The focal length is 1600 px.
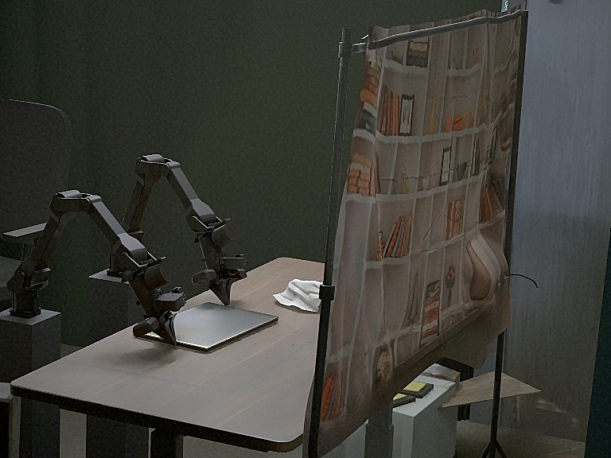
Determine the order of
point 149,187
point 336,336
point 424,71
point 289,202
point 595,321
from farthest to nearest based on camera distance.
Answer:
point 289,202
point 595,321
point 149,187
point 424,71
point 336,336

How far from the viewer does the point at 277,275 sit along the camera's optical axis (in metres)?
4.87

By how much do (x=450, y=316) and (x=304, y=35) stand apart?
2.06 metres

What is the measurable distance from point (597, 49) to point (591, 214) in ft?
1.98

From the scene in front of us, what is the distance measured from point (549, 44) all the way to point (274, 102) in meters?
1.14

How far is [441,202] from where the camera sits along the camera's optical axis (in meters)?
4.21

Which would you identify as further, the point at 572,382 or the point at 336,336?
the point at 572,382

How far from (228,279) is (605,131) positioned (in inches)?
74.62

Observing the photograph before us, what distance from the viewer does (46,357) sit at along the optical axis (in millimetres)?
4359

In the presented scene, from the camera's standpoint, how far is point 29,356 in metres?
4.29

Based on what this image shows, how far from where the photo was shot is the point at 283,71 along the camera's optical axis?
626.8 centimetres

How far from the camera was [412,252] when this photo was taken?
4.03 metres

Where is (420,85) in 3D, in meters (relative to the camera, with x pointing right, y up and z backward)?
(0.280, 0.350, -3.892)

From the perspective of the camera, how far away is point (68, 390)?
3767mm

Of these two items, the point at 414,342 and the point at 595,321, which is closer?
the point at 414,342

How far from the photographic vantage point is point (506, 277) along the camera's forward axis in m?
4.76

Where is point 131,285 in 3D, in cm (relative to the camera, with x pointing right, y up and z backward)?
(-44.3, -14.5, -407.4)
